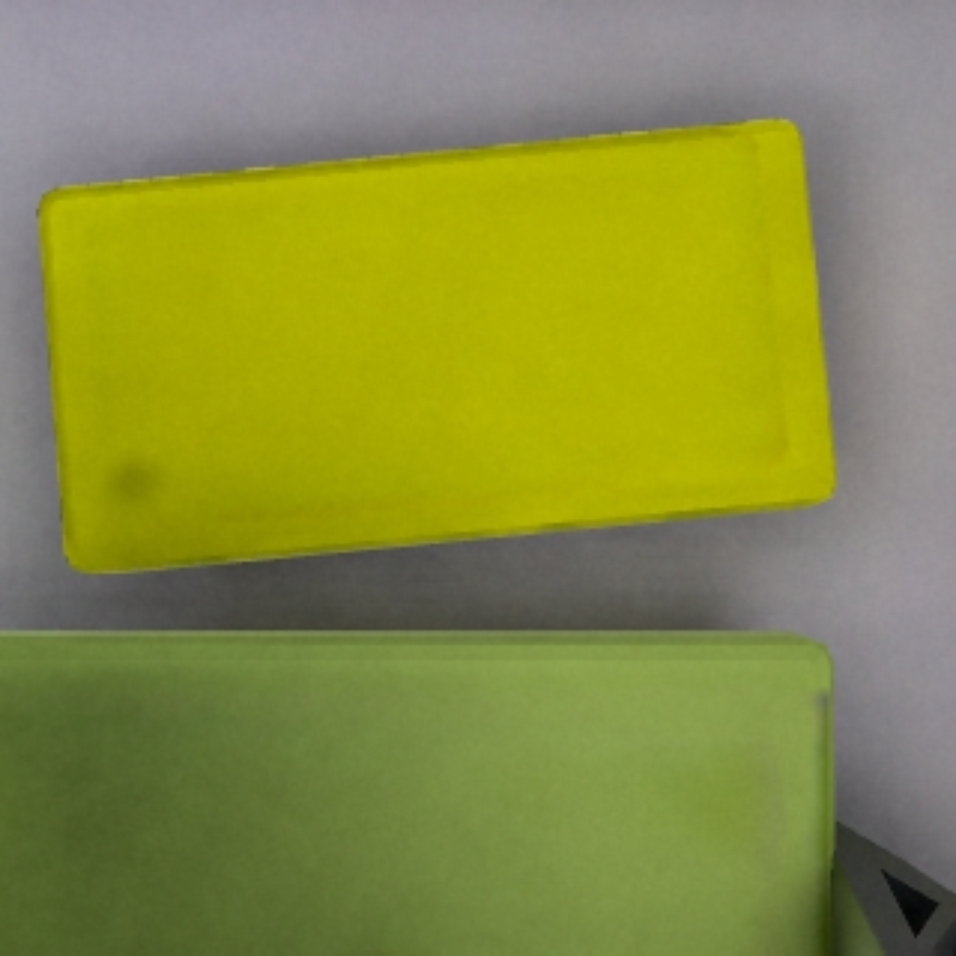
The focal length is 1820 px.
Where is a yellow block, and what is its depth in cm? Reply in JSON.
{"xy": [395, 377], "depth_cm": 14.0}
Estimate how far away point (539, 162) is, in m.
0.140
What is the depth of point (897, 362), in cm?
15.2
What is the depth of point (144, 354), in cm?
14.0
